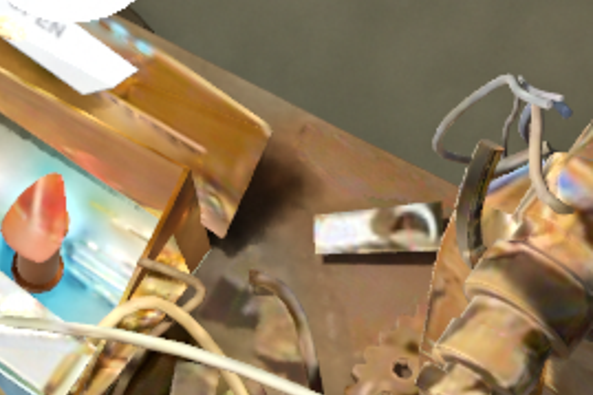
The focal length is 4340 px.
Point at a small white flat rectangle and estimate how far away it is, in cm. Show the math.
Pixel: (393, 223)
Edges: (315, 230), (442, 225)
Size in pixels = sqrt((442 - 315)^2 + (230 - 225)^2) = 127 px
Actual size: about 5.0 cm
Depth = focal length * actual size / size in pixels = 4340 * 5.0 / 127 = 170.9 cm
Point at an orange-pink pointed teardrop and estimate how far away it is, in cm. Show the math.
Pixel: (47, 208)
Edges: (16, 198), (65, 231)
Size in pixels = sqrt((65 - 16)^2 + (231 - 198)^2) = 59 px
Actual size: about 2.3 cm
Depth = focal length * actual size / size in pixels = 4340 * 2.3 / 59 = 169.2 cm
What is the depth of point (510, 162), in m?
1.472
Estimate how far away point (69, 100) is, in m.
1.685
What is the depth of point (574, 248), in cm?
143.7
